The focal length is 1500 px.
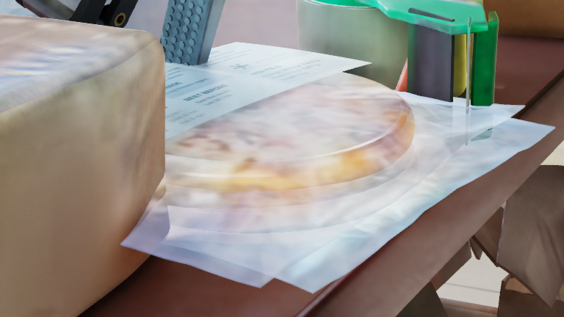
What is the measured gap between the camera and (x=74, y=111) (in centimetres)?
48.6

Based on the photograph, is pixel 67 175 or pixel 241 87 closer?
pixel 67 175

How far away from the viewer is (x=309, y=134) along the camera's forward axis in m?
0.589

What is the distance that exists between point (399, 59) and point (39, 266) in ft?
0.880

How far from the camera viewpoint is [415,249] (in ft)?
1.990

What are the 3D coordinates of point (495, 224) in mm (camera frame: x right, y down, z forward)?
(194, 60, 1363)

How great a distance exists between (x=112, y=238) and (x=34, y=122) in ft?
0.223

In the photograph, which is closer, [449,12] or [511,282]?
[449,12]

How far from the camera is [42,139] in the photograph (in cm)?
47.3

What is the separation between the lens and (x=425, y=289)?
1.012 m

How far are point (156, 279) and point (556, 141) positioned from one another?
0.299 metres

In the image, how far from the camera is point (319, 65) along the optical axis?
67.3cm

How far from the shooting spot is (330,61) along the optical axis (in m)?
0.681

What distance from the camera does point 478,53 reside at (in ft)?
2.134

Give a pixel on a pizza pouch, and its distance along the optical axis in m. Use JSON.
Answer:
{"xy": [322, 131], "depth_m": 0.592}

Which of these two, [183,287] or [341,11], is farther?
[341,11]

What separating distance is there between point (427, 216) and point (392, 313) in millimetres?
43

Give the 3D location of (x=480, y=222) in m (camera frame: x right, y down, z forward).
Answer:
(0.090, 0.029, 0.682)
